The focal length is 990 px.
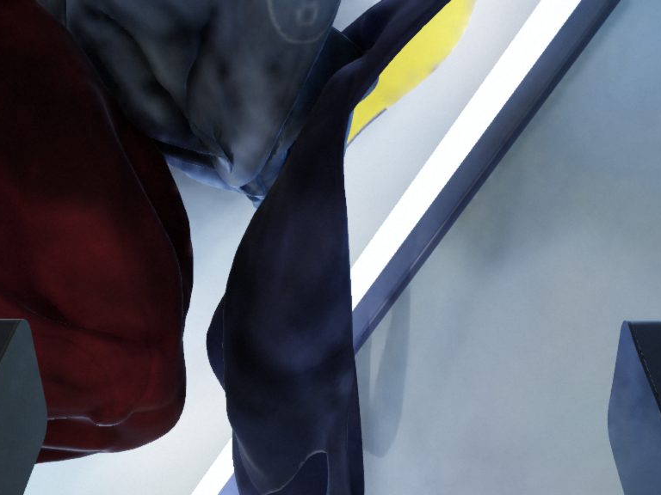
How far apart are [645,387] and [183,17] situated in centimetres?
24.4

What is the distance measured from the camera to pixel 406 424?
491 millimetres

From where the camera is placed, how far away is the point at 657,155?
17.15 inches

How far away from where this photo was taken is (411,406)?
491 mm

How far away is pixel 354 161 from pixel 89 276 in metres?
0.21

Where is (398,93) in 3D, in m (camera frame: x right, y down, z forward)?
(0.033, -0.074, 0.479)

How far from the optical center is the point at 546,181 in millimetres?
469

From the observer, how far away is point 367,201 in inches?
20.73

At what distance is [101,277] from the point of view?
0.32m

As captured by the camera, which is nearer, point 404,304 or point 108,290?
point 108,290

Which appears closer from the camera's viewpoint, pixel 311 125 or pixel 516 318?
pixel 311 125

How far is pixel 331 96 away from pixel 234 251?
0.18m

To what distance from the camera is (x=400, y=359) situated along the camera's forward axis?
0.50 metres

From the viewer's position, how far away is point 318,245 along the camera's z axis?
304 mm

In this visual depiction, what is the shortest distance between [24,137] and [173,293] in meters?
0.07

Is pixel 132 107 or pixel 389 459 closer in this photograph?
pixel 132 107

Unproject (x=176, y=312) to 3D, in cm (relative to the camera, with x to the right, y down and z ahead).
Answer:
(-5.1, 2.2, 33.2)
